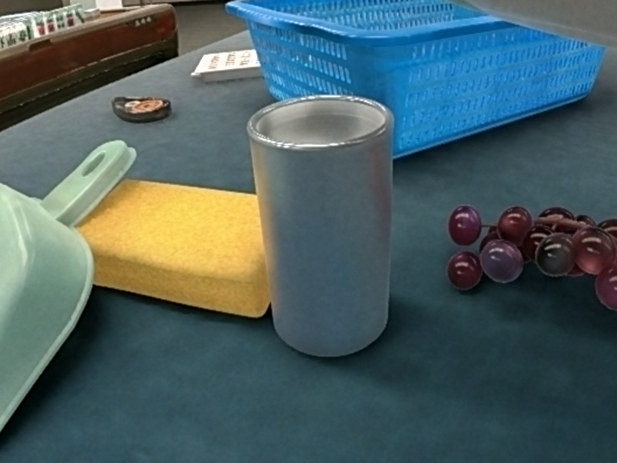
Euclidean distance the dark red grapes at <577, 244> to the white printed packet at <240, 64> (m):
0.49
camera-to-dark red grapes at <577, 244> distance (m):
0.19
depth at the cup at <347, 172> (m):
0.17
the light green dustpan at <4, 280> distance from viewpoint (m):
0.19
